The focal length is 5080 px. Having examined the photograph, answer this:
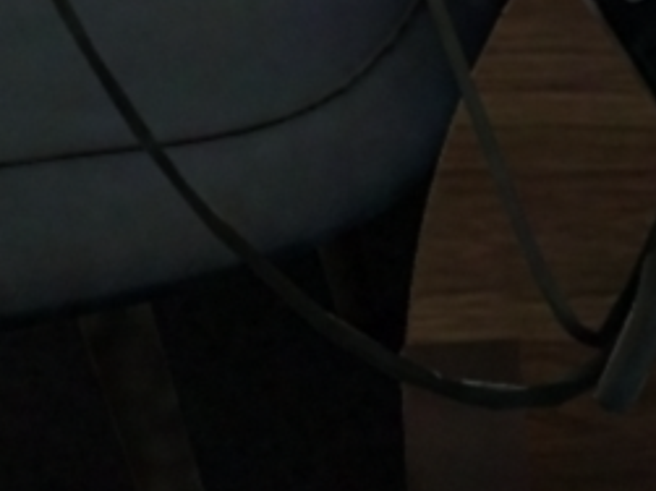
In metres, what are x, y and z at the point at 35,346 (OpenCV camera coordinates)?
(-0.158, 0.054, 2.748)

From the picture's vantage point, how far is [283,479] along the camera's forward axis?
2660mm

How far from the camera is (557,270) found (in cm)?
116.2

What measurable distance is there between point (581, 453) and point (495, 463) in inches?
0.77

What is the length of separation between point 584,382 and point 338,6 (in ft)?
4.492

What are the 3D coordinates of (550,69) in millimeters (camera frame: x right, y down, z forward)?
(53, -42, 1216)

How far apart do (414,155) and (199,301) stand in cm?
54.4

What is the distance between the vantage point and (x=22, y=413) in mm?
2708

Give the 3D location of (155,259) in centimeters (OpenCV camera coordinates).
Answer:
(-7.4, 0.6, 218.2)

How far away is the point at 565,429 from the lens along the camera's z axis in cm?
112.2

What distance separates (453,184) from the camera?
118.6 cm

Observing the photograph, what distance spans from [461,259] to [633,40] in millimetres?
167

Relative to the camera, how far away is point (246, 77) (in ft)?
7.322

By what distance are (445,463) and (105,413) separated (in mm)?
1598

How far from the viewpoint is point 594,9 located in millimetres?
1012

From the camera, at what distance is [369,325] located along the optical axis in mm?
2733

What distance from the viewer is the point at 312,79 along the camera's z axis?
2.235m
